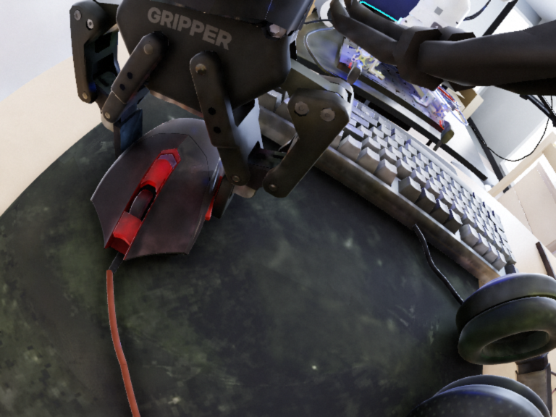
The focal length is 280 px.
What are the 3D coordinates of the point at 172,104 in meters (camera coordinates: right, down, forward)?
(-0.095, -0.094, 0.227)

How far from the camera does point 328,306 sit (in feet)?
0.56

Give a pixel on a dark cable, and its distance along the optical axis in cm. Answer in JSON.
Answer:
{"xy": [456, 297], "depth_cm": 21.5}

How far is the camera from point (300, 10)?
0.08 meters

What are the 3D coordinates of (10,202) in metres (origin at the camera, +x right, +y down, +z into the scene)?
(-0.179, -0.004, 0.125)

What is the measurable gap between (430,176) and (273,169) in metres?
0.22

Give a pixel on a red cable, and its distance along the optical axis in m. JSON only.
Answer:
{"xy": [130, 398], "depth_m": 0.095}

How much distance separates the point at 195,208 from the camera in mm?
146

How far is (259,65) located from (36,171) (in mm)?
176

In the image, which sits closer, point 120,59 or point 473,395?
point 473,395

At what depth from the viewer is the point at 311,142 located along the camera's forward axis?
10.7 cm

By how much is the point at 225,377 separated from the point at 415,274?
0.583 ft

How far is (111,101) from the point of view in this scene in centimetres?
11.8

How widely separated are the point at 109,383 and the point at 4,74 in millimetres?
646

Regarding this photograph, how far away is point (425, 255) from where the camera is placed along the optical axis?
0.747 feet

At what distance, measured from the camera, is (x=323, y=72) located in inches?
19.86

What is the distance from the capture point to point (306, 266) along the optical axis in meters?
0.18

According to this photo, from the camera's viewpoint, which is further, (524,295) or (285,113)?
(285,113)

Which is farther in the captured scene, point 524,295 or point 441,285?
point 441,285
